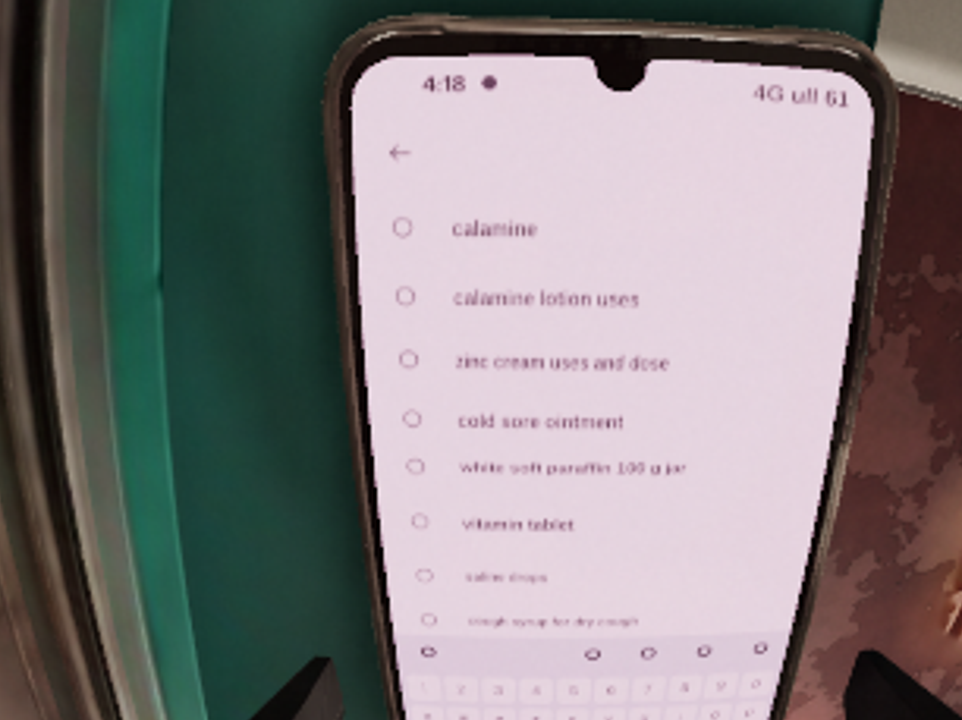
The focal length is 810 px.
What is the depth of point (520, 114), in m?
0.100
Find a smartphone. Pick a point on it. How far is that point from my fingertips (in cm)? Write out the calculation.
Where the fingertips would meet: at (598, 687), depth ≈ 12.7 cm
Smartphone: at (520, 523), depth ≈ 12.2 cm
Ahead = object depth - fingertip depth = 12.2 - 12.7 = -0.5 cm
Right of the fingertips ≈ -1.3 cm
Down from the fingertips ≈ -3.0 cm
Straight-line distance = √(ahead² + right² + down²) = √((-0.5)² + (-1.3)² + (-3.0)²) = 3.3 cm
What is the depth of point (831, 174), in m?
0.103
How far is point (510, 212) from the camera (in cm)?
10.5
